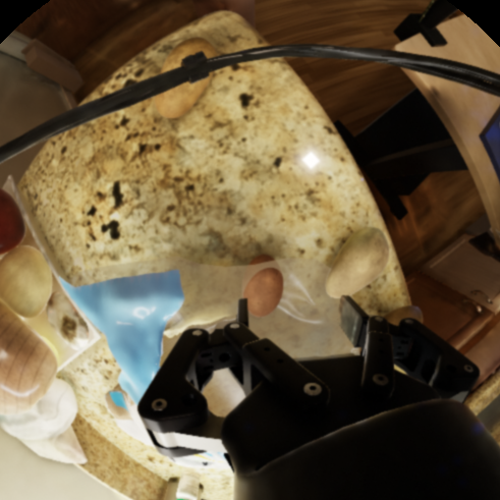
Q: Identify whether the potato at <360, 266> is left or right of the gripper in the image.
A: right
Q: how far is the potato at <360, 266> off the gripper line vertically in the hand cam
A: 20 mm up
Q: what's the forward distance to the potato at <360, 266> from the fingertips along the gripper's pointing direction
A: 39 mm
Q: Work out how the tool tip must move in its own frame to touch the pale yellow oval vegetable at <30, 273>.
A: 284 mm to the left, then 18 mm up, then 30 mm forward
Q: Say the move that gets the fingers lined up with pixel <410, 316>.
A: 149 mm to the right, then 36 mm down
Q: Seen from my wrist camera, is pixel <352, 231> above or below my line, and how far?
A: 47 mm up
